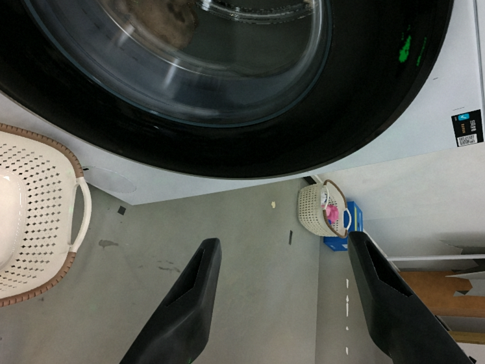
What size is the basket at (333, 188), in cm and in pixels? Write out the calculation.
Actual span ~ 27.0 cm
Edges: (314, 184), (330, 236)
Span in the image = sqrt((330 - 314)**2 + (236 - 184)**2) = 54 px
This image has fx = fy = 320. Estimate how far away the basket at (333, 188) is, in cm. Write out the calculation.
Depth = focal length * actual span / span in the image = 320 * 27.0 / 54 = 160.0 cm
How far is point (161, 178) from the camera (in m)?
0.584
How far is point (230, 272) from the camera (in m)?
1.018
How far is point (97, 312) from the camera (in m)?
0.649
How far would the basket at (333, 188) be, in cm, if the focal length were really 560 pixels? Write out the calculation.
Depth = focal length * actual span / span in the image = 560 * 27.0 / 54 = 280.0 cm
